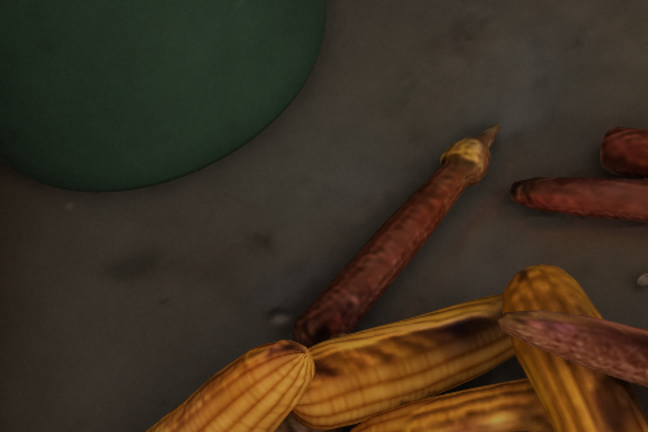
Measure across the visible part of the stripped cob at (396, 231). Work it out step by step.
True size ≈ 2.5 cm
Opposite edges: (385, 221), (418, 250)
Apparent size = sqrt((418 - 385)^2 + (250 - 221)^2) = 44 px
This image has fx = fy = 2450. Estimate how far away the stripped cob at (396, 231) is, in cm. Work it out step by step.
Depth = focal length * true size / apparent size = 2450 * 2.5 / 44 = 139.2 cm
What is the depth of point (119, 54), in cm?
137.3
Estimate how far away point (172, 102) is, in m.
1.419
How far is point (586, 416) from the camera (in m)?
1.200
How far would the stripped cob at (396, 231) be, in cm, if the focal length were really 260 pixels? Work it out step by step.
Depth = focal length * true size / apparent size = 260 * 2.5 / 44 = 14.8 cm
